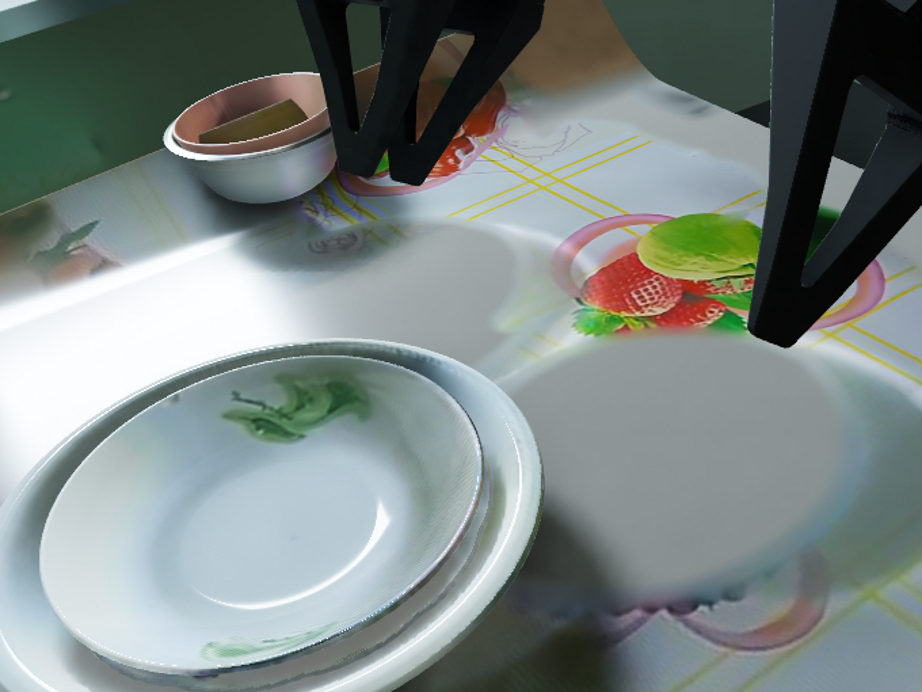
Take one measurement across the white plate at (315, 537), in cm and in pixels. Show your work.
Real size: about 16.2 cm
Opposite edges: (42, 588), (481, 442)
Apparent size = sqrt((481 - 42)^2 + (588 - 442)^2) = 463 px
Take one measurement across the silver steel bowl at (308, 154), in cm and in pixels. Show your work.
Real size: about 9.0 cm
Opposite edges: (185, 159), (333, 166)
Apparent size = sqrt((333 - 185)^2 + (166 - 159)^2) = 148 px
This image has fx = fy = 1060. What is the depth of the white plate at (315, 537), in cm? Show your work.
Distance from the camera = focal length * real size / apparent size = 1060 * 16.2 / 463 = 37.1 cm
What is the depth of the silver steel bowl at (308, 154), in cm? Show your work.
Distance from the camera = focal length * real size / apparent size = 1060 * 9.0 / 148 = 64.5 cm
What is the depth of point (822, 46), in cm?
21.2
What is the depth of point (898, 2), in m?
0.222
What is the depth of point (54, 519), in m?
0.392
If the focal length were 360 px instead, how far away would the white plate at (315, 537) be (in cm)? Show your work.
Distance from the camera = focal length * real size / apparent size = 360 * 16.2 / 463 = 12.6 cm
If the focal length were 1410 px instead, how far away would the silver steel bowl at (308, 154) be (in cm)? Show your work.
Distance from the camera = focal length * real size / apparent size = 1410 * 9.0 / 148 = 85.7 cm
